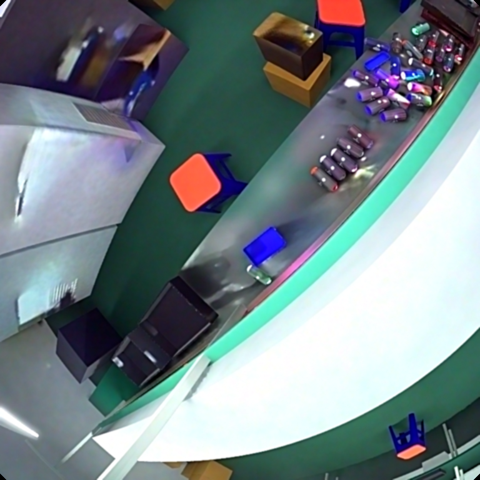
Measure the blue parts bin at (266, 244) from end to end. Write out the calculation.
True size ≈ 16.6 cm
Opposite edges: (249, 258), (279, 234)
Apparent size = sqrt((279 - 249)^2 + (258 - 234)^2) = 38 px
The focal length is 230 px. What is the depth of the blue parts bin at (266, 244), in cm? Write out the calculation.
Depth = focal length * true size / apparent size = 230 * 16.6 / 38 = 100.5 cm
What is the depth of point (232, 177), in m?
1.465
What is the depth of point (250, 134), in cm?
159.3
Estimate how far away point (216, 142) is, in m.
1.686
